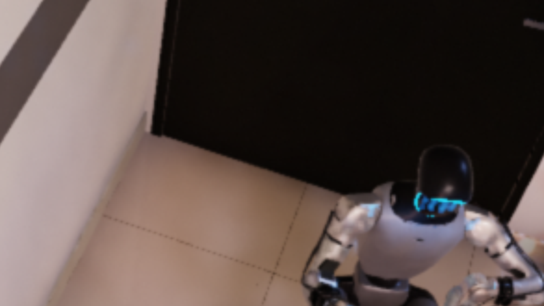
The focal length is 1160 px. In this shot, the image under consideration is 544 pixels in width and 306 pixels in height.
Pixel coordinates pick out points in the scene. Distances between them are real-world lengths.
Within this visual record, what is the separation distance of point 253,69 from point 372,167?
21.01 inches

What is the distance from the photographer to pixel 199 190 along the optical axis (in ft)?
13.03

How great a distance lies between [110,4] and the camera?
3099 millimetres

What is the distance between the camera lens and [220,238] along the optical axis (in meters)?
3.85

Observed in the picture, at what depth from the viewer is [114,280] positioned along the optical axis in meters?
3.66

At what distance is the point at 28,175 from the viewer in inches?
111.41

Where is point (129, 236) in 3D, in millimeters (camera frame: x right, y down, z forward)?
(-471, 275, 3790)

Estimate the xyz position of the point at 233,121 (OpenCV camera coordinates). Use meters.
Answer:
(-0.133, -0.107, 3.954)

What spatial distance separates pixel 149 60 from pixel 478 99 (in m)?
1.07

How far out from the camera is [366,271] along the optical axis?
278.9 cm

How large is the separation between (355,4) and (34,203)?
114.5cm

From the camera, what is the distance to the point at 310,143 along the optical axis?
154.51 inches

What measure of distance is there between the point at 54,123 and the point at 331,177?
52.66 inches

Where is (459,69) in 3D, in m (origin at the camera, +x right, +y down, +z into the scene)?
(0.556, -0.247, 3.531)

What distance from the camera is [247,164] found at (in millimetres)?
4086

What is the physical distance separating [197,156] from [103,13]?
1.10m

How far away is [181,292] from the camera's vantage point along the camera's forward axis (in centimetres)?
367.7

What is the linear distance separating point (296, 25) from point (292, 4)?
7.7 centimetres
